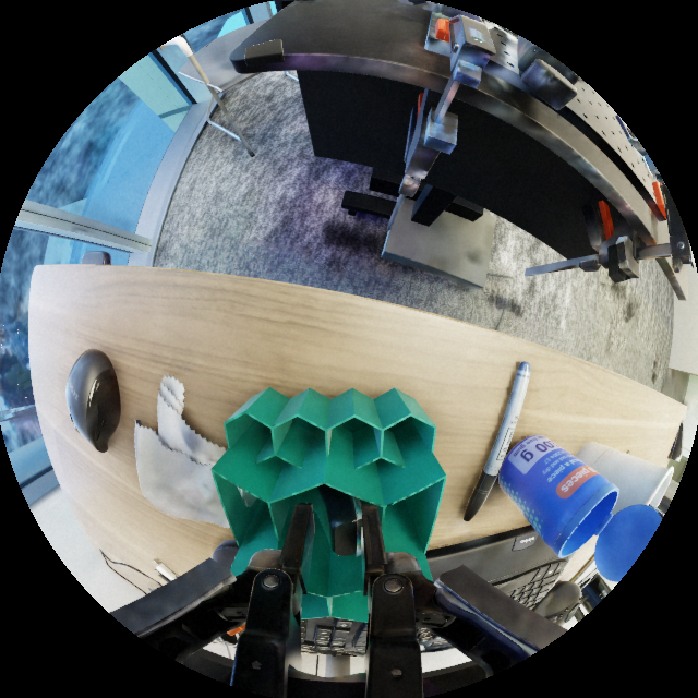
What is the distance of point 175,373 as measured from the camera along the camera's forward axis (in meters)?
0.145

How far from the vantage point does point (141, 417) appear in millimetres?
150

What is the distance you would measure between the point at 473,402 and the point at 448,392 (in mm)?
22

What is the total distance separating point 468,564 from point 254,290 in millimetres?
294

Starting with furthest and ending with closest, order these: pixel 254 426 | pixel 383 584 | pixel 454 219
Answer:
pixel 454 219, pixel 254 426, pixel 383 584

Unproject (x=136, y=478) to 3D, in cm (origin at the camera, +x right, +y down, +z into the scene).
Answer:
(-21.6, 13.2, 15.9)

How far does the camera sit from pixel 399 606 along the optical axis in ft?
0.128

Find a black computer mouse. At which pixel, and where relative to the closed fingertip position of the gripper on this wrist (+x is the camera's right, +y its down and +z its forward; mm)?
(91, 376), offset (-203, -53, 26)

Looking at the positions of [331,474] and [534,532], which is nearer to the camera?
[331,474]

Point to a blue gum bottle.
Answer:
(536,484)

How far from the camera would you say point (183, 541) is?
6.71 inches

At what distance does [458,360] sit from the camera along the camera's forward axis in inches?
5.70

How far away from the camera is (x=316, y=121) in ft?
0.748

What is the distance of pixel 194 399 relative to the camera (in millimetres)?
147

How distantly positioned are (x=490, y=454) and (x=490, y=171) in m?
0.340

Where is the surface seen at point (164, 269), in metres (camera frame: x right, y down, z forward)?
(-0.133, -0.057, 0.136)

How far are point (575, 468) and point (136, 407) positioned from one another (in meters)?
0.326

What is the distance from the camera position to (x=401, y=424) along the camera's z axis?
0.486 feet

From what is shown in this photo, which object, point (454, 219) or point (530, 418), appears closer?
point (530, 418)
